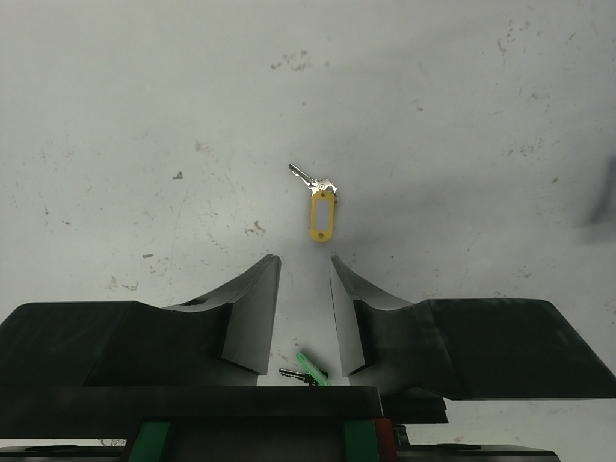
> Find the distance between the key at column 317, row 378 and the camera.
approx. 206 millimetres
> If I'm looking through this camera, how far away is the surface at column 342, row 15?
approx. 194 millimetres
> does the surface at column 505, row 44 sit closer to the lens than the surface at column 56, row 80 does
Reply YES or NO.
YES
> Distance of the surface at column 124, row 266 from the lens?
approx. 239 millimetres
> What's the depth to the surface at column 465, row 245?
approx. 203 millimetres
